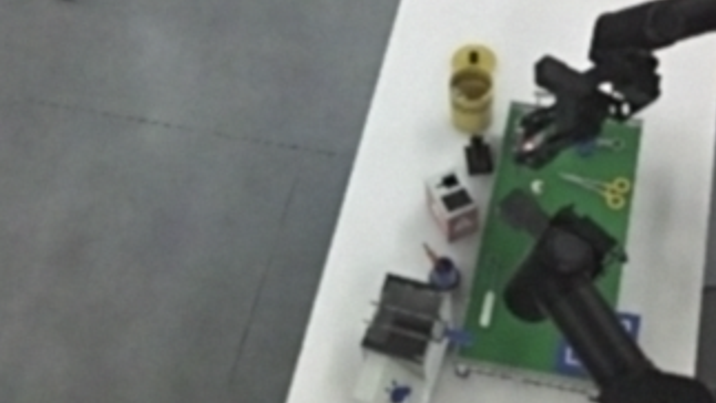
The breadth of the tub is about 0.3 ft.
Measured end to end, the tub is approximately 0.4 ft.
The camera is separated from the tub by 6.8 ft.
